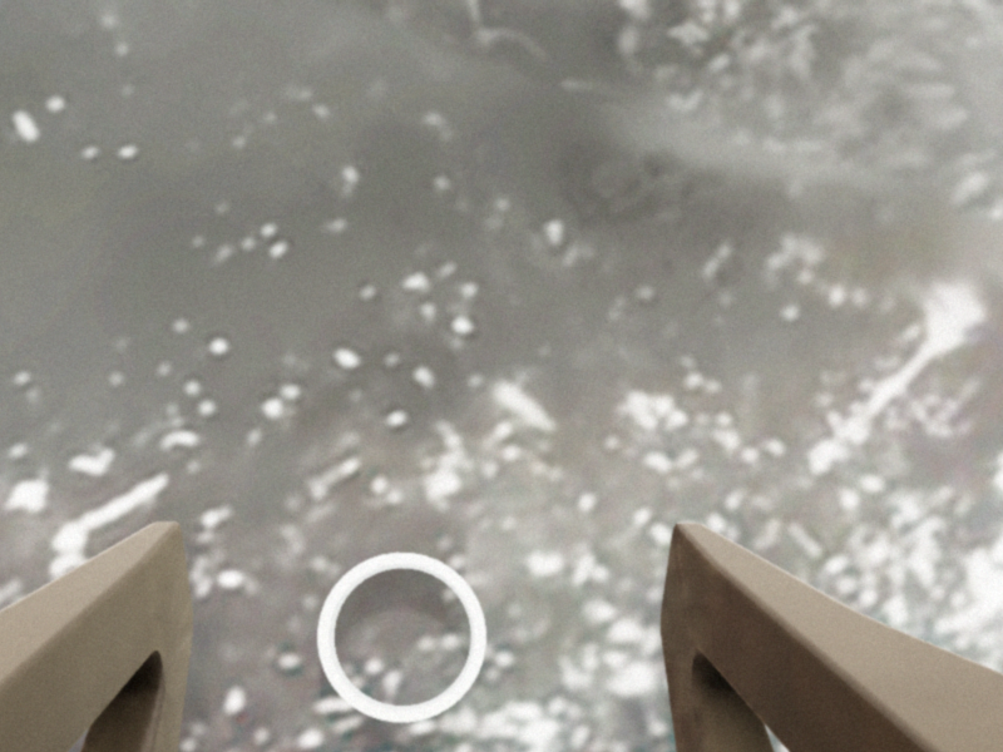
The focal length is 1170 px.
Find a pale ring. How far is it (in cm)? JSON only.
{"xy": [462, 687], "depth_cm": 14.0}
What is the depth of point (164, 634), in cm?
11.6
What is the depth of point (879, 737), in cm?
7.3
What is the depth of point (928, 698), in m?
0.07
